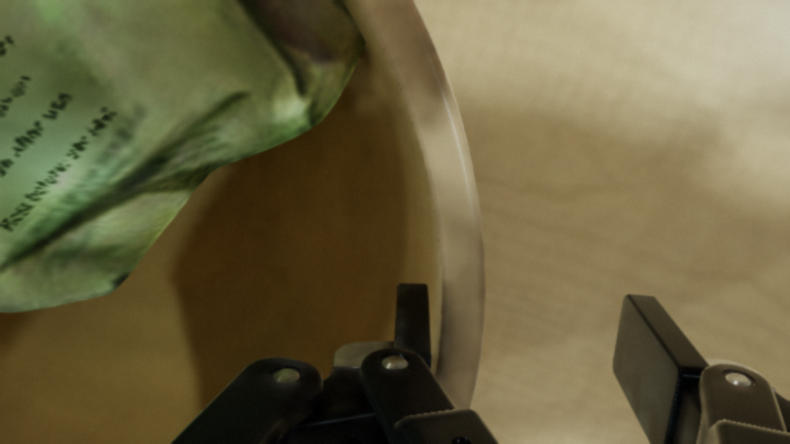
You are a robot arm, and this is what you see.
**Is the surface at 380,121 beyond where the jaws end up after a 100 mm advance along their pointing direction? (yes/no)**
no

**Lateral offset, tool tip to the surface at 530,306?**
right 23 mm

**In tool terms, how much left/right and up/down until the tool tip points at the surface at 380,121?**
left 37 mm, up 39 mm

